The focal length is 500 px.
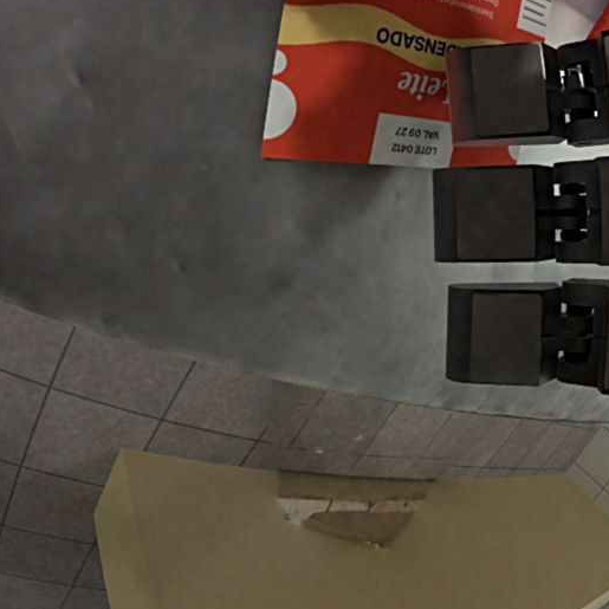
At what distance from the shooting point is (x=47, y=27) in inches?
3.94

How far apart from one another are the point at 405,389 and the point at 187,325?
107 mm

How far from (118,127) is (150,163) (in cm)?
1.4

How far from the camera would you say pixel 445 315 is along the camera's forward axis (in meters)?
0.206

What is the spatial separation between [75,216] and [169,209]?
1.09 inches

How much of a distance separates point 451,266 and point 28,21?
6.66 inches

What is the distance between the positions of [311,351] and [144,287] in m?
0.068

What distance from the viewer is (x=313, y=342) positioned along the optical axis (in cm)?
18.5

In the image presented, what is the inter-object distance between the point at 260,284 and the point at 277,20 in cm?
8.2

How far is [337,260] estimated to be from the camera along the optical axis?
0.170 m

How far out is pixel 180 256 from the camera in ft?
0.484

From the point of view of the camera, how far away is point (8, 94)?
0.105m

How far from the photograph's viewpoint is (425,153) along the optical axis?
0.156 metres

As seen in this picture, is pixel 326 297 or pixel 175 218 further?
pixel 326 297

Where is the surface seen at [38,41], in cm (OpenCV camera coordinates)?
(-6.9, -6.2, 10.1)

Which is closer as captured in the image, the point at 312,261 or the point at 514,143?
the point at 514,143

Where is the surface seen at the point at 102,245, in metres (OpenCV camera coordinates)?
(-0.059, -0.015, 0.136)

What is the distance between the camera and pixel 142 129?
12.4 centimetres

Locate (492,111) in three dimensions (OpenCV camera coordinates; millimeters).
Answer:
(52, -53, 125)

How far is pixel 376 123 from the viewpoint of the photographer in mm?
144
